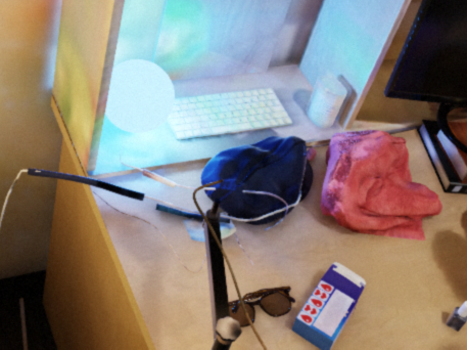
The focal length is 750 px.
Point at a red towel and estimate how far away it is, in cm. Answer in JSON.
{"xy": [364, 164], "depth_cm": 144.2}
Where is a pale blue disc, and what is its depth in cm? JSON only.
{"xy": [130, 89], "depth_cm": 140.5}
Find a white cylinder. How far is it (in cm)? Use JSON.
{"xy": [319, 103], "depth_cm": 163.2}
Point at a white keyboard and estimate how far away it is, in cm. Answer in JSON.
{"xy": [217, 112], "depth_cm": 159.8}
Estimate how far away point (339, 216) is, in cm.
142.0
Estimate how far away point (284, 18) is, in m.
1.662
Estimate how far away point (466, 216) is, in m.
1.588
